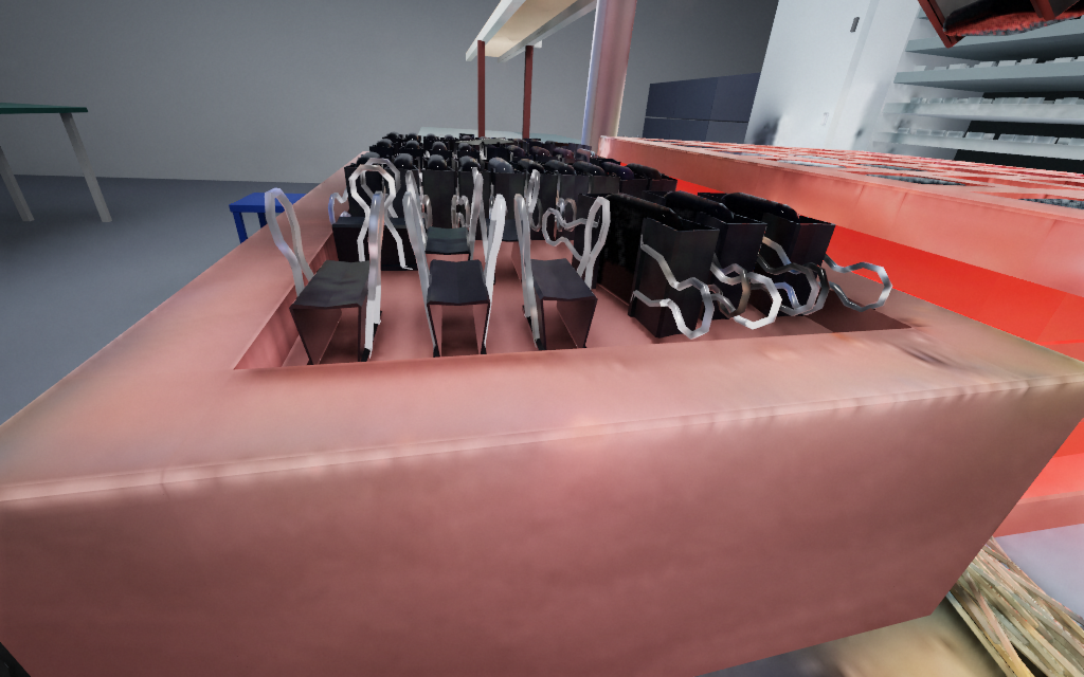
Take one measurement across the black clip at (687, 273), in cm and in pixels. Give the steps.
True size ≈ 3.3 cm
Edge pixels: (677, 334), (696, 222)
Size in the image = sqrt((696 - 677)^2 + (334 - 222)^2) = 114 px
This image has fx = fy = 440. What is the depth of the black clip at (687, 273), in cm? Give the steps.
Depth = focal length * true size / size in the image = 440 * 3.3 / 114 = 12.7 cm
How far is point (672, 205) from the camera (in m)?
0.164
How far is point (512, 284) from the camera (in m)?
0.169
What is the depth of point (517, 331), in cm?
13.2
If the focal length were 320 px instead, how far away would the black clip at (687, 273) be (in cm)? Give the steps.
Depth = focal length * true size / size in the image = 320 * 3.3 / 114 = 9.3 cm
